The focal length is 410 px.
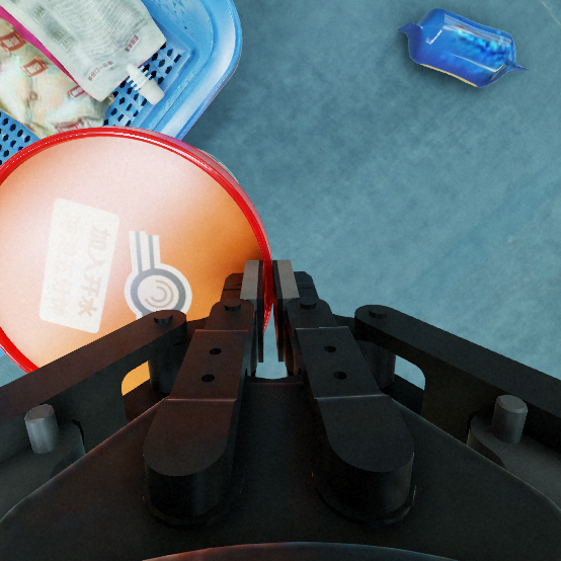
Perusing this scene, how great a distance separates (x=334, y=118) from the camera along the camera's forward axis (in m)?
0.37

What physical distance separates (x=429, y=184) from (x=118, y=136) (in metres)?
0.33

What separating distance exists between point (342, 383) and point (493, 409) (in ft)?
0.11

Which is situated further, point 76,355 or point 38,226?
point 38,226

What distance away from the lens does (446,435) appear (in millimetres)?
74

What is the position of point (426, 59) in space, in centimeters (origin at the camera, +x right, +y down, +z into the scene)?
(11.7, -17.8, 32.9)

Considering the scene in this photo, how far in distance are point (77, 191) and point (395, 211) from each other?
1.064 ft

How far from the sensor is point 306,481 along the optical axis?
6.4 centimetres

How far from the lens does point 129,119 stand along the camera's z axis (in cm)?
36.3

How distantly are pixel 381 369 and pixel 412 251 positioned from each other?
33.6 centimetres

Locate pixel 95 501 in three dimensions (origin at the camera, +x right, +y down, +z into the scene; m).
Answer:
(-0.027, 0.032, 0.061)

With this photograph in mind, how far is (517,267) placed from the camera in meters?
0.44

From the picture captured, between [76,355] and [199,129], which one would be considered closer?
[76,355]

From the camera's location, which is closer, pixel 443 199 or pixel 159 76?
pixel 159 76

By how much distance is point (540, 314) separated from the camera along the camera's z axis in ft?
1.51

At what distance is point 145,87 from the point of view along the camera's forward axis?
1.085ft

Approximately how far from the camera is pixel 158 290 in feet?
0.53

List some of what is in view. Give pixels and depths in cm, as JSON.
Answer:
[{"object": "blue snack packet", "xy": [464, 46], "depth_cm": 31.6}]
